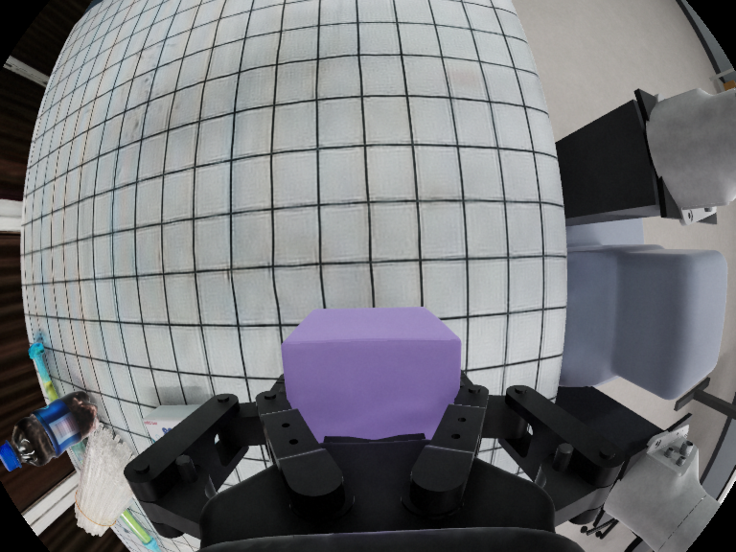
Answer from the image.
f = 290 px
Input: In the wrist cam view, is the dark cola bottle at column 71, row 408 up or down from where the gripper points, and by how much, in cm? No need to be exact. Positive means down.
Output: 10
Input: Tell me the sideways distance I'd have to cover to line up with the dark cola bottle at column 71, row 408. (Unit: cm) No need to be exact. Count left as positive.
Output: 34
Input: What is the forward (approach-axis) distance from the jaw tips to the dark cola bottle at column 71, row 408, in cm? No need to be exact.
Output: 3
